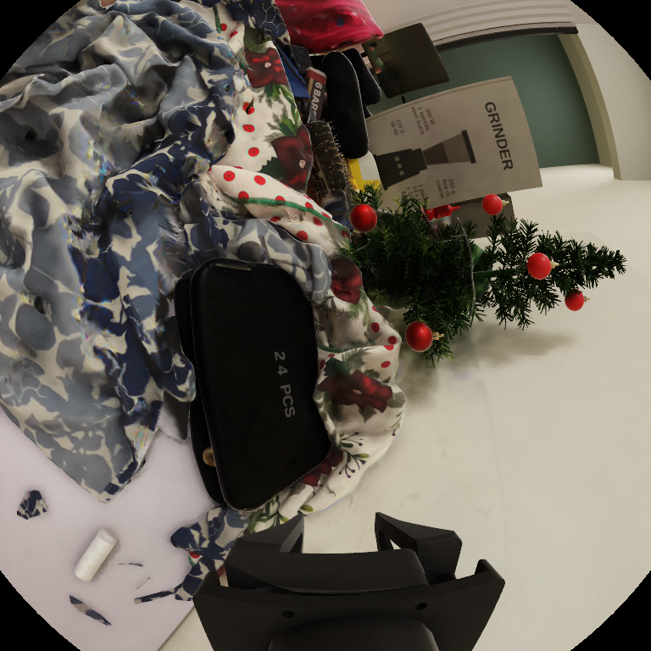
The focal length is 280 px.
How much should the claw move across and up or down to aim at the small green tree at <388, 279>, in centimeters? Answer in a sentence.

You point straight at the small green tree at <388, 279> after moving 8 cm to the right and 22 cm up.

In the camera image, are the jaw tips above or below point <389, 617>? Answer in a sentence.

In the camera image, the jaw tips are above point <389, 617>.

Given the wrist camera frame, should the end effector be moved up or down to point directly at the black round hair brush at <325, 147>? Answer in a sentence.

For the fingers to point right at the black round hair brush at <325, 147>, the wrist-cam view says move up.

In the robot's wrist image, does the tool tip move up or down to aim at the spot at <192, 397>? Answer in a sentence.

For the jaws to point directly at the spot at <192, 397>, the camera frame direction is up.

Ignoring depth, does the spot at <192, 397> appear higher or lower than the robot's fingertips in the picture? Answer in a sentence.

The spot at <192, 397> is higher in the picture.

